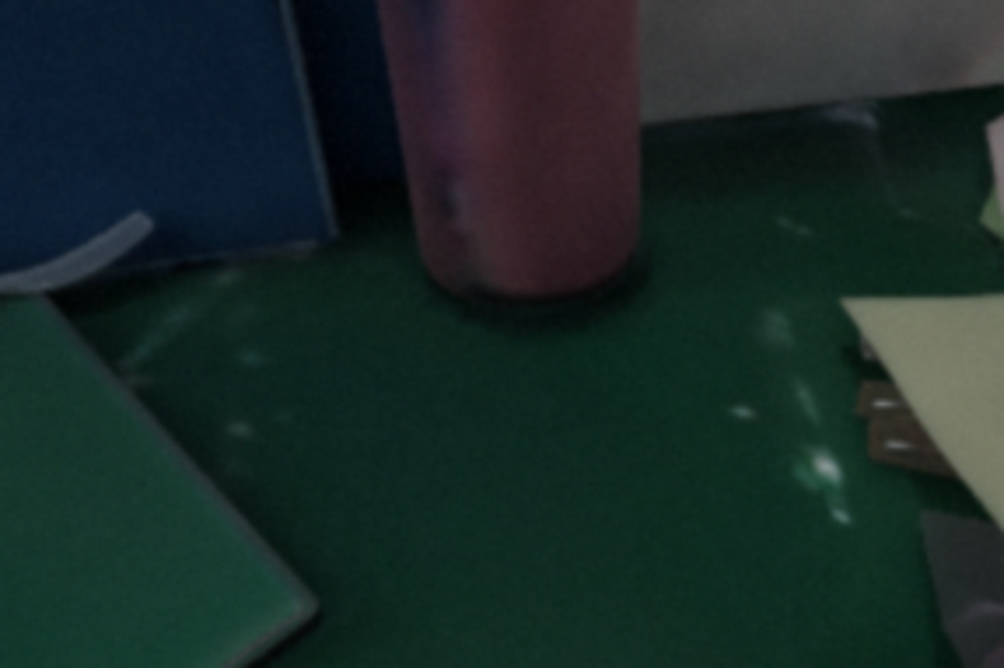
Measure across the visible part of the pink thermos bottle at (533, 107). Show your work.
Actual size ≈ 6.8 cm
Edge pixels: (396, 113), (639, 104)
Size in the image = √((639 - 396)² + (113 - 104)²) = 243 px
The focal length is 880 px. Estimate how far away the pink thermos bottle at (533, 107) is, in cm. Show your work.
Depth = focal length · actual size / size in the image = 880 · 6.8 / 243 = 24.6 cm
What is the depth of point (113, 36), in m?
0.254
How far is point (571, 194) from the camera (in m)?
0.249
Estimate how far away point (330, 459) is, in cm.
23.4
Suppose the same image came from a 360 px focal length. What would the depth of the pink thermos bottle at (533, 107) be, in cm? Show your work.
Depth = focal length · actual size / size in the image = 360 · 6.8 / 243 = 10.1 cm
